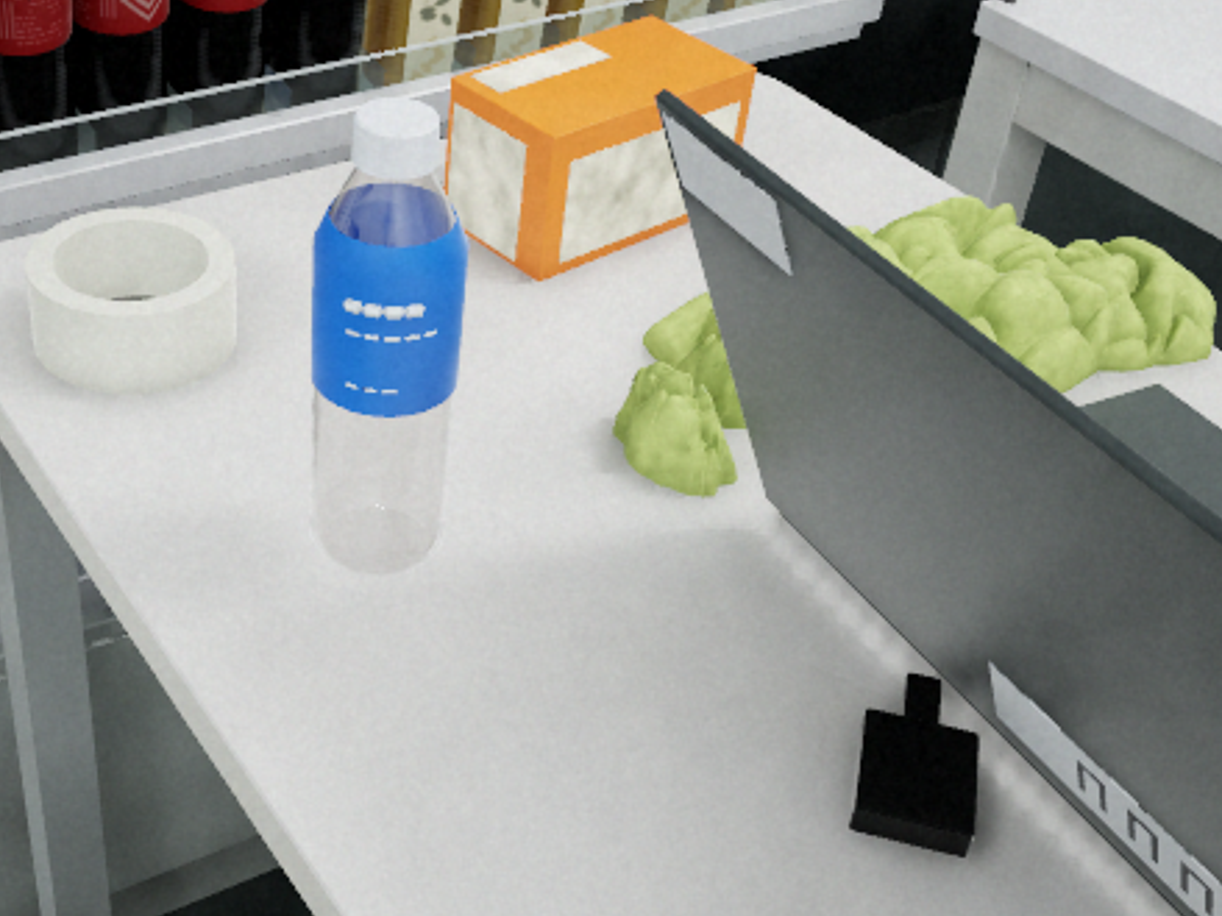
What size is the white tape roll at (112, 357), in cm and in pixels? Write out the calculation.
Real size ~ 10.3 cm
Opposite edges: (27, 302), (236, 302)
Size in the image = 236 - 27 = 209 px
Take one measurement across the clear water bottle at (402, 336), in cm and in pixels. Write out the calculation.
Real size ~ 6.0 cm
Opposite edges: (312, 336), (461, 337)
Size in the image = sqrt((461 - 312)**2 + (337 - 336)**2) = 149 px
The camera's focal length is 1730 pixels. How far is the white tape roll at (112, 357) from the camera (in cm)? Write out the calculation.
Depth = focal length * real size / size in the image = 1730 * 10.3 / 209 = 85.3 cm
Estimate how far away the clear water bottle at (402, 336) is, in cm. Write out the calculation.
Depth = focal length * real size / size in the image = 1730 * 6.0 / 149 = 69.7 cm
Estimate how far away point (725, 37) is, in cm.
128.1
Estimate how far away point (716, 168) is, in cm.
60.2
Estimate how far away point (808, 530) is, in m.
0.755
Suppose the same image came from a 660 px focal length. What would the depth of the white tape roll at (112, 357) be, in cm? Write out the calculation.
Depth = focal length * real size / size in the image = 660 * 10.3 / 209 = 32.5 cm
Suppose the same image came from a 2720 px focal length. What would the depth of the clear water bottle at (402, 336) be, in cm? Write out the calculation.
Depth = focal length * real size / size in the image = 2720 * 6.0 / 149 = 109.5 cm
